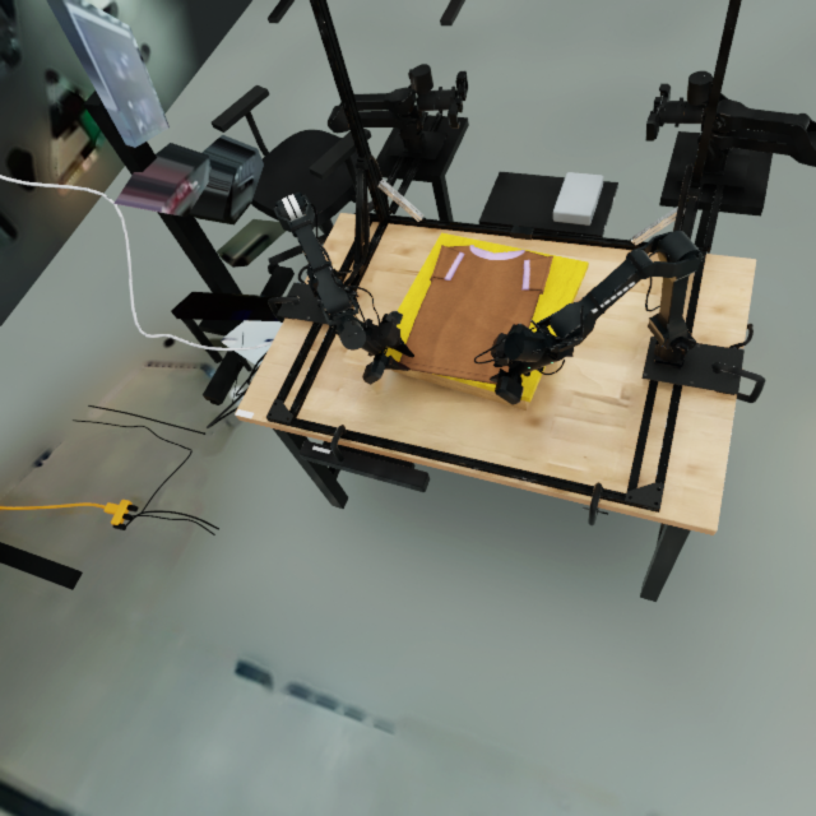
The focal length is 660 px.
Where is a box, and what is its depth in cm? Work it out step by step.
Position in the image: (582, 205)
Endpoints: (559, 192), (596, 203)
Apparent size = √((596 − 559)² + (203 − 192)²) = 39 px
Actual size ≈ 11.5 cm
Distance = focal length × actual size ÷ apparent size = 660 × 11.5 ÷ 39 = 194.6 cm
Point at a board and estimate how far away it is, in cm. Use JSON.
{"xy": [409, 300], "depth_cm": 174.8}
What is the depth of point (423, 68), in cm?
194.6
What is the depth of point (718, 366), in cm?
153.6
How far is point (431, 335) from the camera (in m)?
1.668
